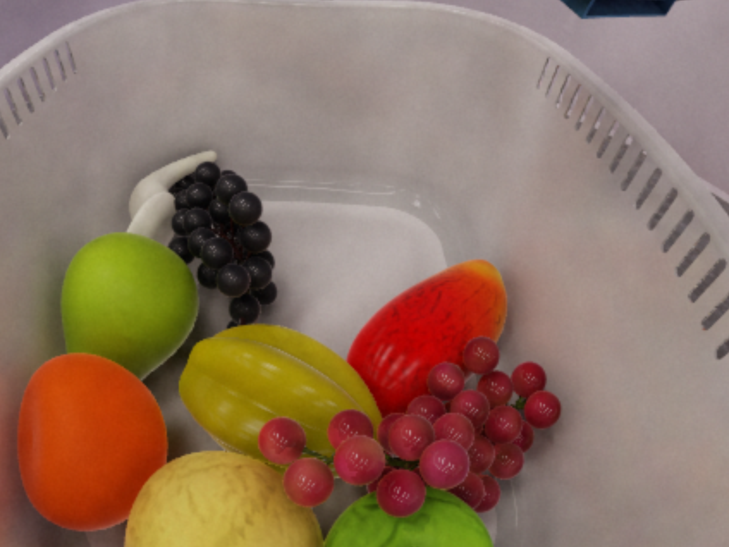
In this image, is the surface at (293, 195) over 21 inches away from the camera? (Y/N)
N.

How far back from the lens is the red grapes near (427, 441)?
About 5.9 inches.

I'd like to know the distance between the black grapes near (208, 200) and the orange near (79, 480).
Best guess: 6.7 inches.

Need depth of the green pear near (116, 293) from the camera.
Roughly 6.9 inches.

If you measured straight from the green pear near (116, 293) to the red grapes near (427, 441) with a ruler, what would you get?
The distance is about 5.4 inches.

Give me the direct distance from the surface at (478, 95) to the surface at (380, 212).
4.3 inches

